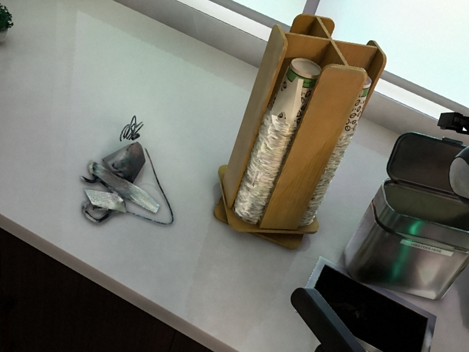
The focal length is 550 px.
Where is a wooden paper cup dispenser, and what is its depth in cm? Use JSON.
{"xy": [328, 127], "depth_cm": 108.6}
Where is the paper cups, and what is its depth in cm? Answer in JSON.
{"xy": [262, 171], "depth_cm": 115.9}
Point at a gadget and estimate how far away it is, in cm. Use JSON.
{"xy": [118, 162], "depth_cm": 127.8}
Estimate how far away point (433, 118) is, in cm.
172.6
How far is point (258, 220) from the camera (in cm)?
125.2
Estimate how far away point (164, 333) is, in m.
1.135
